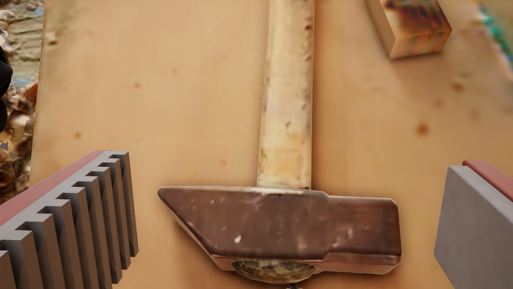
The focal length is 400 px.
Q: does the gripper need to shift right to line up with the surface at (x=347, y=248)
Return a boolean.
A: True
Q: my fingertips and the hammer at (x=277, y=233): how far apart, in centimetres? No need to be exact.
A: approx 4cm
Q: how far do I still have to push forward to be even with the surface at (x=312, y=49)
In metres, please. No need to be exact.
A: Around 0.08m to go.
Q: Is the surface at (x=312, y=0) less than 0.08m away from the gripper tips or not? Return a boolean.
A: False
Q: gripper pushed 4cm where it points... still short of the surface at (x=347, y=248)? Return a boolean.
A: False
